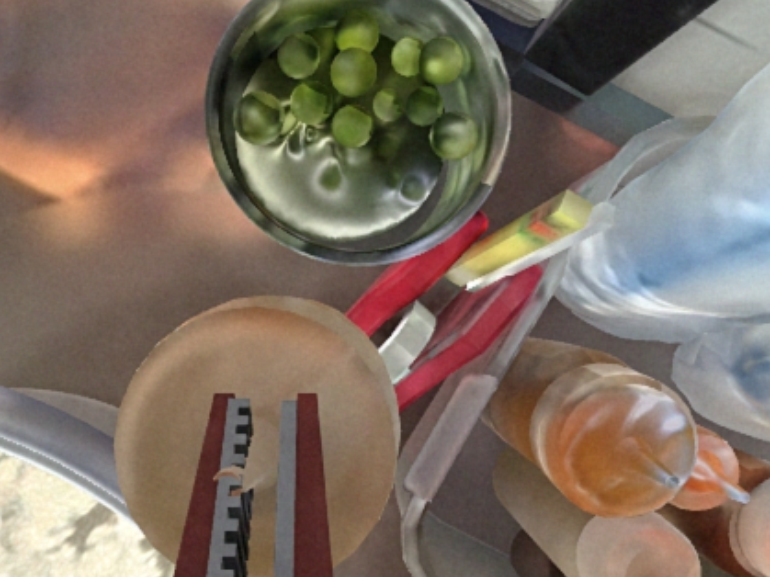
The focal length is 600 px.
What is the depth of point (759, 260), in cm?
21.6
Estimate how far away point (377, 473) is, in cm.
13.0
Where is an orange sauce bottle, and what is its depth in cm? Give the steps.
Pixel: (638, 467)
Edges: (558, 490), (631, 368)
Span in pixels = sqrt((631 - 558)^2 + (490 - 368)^2) = 142 px
Physical span: about 6.3 cm
Distance from the camera = focal length * physical span / span in pixels = 600 * 6.3 / 142 = 26.6 cm
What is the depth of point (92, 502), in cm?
39.7
